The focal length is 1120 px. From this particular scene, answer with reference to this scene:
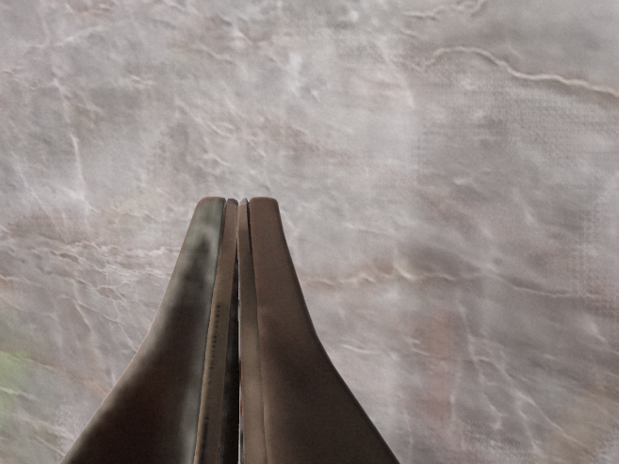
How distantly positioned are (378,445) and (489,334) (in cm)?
15.3

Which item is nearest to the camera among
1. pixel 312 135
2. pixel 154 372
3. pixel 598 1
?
pixel 154 372

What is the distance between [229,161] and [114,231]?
61mm

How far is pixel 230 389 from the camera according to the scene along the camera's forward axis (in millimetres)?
129

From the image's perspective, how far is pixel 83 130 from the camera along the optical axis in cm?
31.5

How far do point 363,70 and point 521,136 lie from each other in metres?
0.039

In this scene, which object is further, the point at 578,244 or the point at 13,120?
the point at 13,120

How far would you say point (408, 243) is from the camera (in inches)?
10.31

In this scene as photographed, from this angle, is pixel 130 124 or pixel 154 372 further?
pixel 130 124

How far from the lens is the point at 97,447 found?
110 mm

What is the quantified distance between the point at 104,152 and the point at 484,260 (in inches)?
4.71

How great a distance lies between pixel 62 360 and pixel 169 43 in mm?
151

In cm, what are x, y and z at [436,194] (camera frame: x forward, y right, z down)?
(25.0, 2.8, -0.8)

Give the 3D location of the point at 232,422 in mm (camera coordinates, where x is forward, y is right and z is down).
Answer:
(136, -9, 23)

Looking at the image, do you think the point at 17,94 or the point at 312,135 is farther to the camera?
the point at 17,94

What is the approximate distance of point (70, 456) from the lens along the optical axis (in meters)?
0.110

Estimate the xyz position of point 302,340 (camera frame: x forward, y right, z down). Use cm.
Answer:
(12.3, -0.1, 1.2)

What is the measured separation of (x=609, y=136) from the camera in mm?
217

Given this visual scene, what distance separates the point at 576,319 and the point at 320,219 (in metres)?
0.067

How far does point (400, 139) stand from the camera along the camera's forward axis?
24.8 centimetres

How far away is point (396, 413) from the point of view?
29.4 cm

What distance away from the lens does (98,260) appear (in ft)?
1.124

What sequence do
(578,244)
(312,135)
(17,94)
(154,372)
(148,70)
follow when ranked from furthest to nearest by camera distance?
(17,94) > (148,70) > (312,135) > (578,244) > (154,372)
